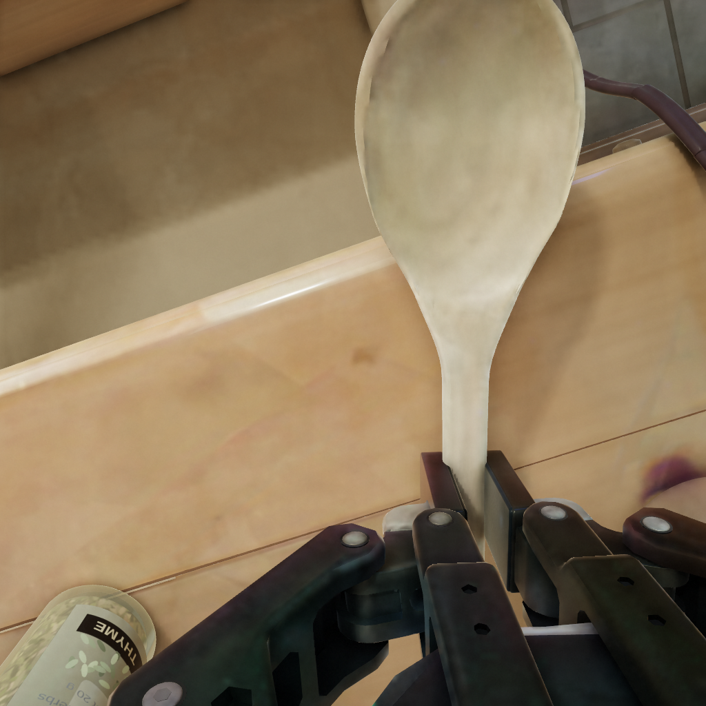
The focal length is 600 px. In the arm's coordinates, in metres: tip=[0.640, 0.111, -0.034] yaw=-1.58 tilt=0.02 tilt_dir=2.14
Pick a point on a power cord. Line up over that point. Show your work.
Power cord: at (648, 93)
Where the gripper would land: (443, 443)
Offset right in the picture: about 0.066 m
Offset up in the picture: about 0.109 m
Picture right, in the arm's axes = (cos(yaw), sin(yaw)) = (cos(-1.58), sin(-1.58)) = (-0.009, -1.000)
Picture up, in the arm's axes = (-sin(yaw), cos(yaw)) = (1.000, -0.009)
Move = offset right * picture right + offset up * picture up = 0.066 * (-0.009, -1.000) + 0.109 * (1.000, -0.009) = (0.108, -0.067) m
Goal = tip + move = (0.640, 0.111) + (0.108, -0.067) = (0.748, 0.044) m
Distance to move = sqrt(0.108^2 + (-0.067)^2) = 0.127 m
Lined up before moving (within 0.02 m)? 0.127 >= 0.02, so no
